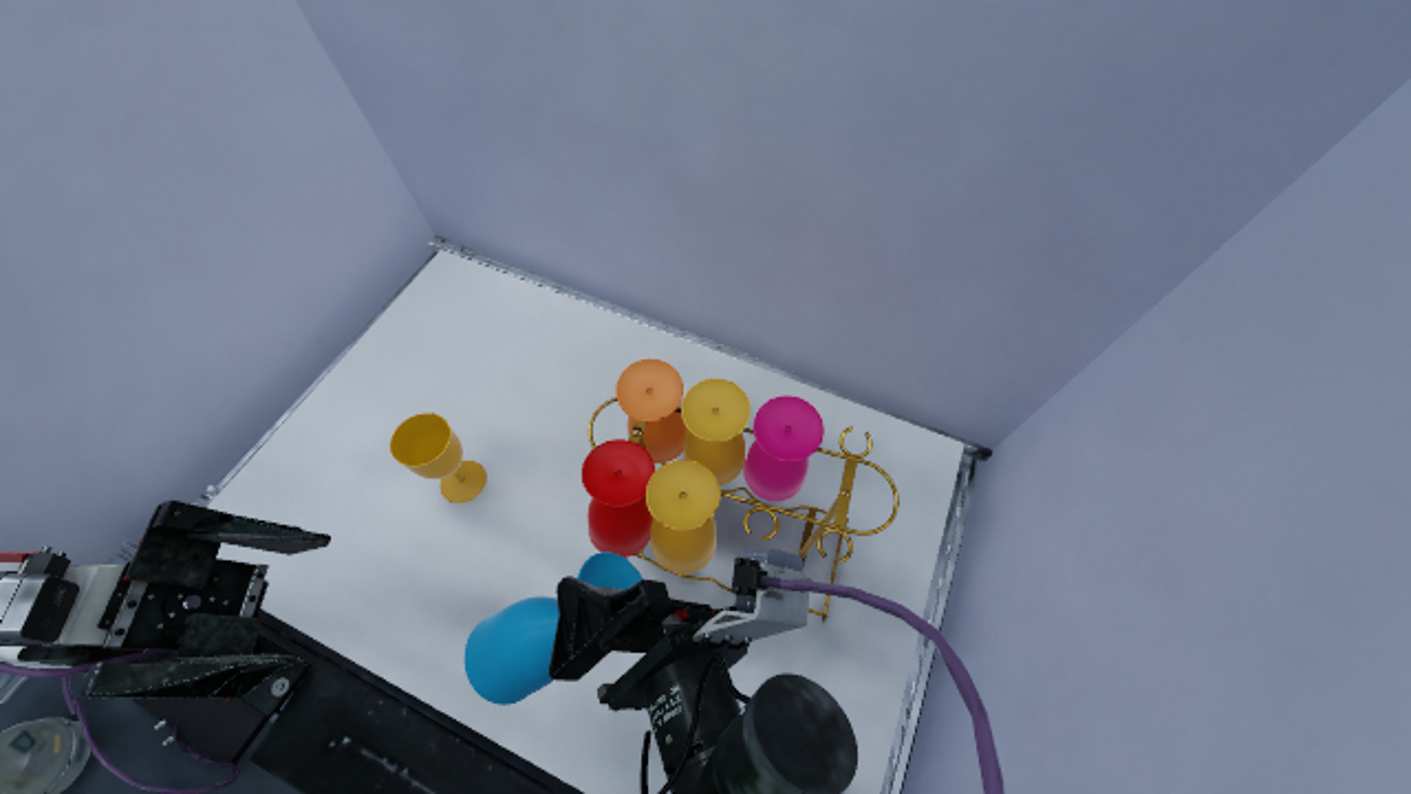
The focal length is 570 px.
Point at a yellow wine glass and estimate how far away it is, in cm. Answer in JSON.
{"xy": [693, 545], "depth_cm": 63.3}
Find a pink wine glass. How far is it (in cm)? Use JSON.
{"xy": [794, 440], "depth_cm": 60.2}
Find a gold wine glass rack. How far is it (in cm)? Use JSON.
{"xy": [854, 459], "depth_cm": 59.7}
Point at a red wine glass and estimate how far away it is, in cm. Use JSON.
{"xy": [618, 464], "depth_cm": 59.0}
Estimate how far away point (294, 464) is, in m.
0.95
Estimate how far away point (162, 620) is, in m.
0.46
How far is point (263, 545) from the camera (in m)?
0.49
